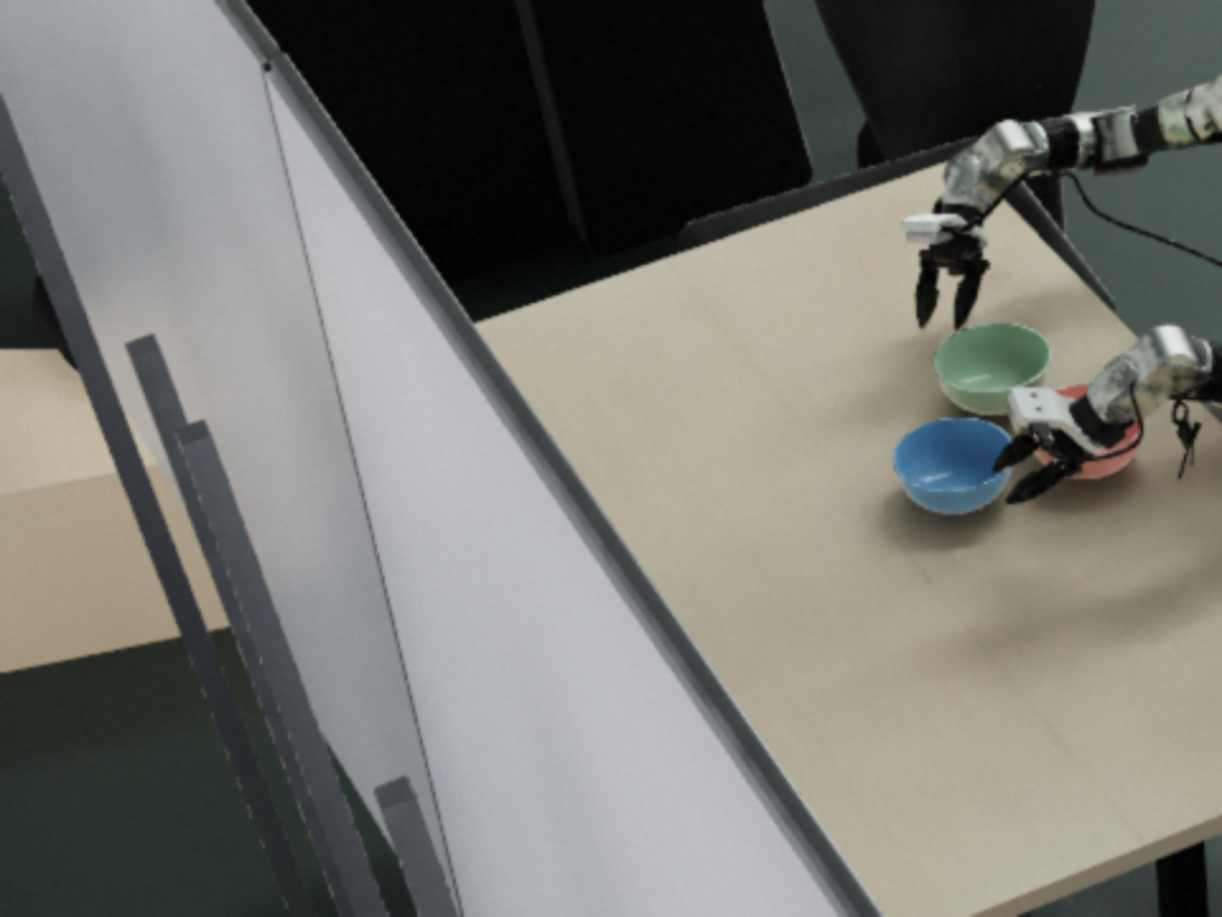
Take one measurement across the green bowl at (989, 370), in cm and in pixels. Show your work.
Physical span ≈ 12.8 cm
Edges: (934, 369), (1048, 369)
Span in pixels = 1048 − 934 = 114 px
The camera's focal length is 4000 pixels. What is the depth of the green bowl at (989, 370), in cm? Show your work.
Depth = focal length × physical span / span in pixels = 4000 × 12.8 / 114 = 449.1 cm
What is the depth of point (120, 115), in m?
4.33
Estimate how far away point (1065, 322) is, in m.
4.62
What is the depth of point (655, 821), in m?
3.03
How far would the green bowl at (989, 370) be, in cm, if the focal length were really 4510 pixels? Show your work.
Depth = focal length × physical span / span in pixels = 4510 × 12.8 / 114 = 506.4 cm
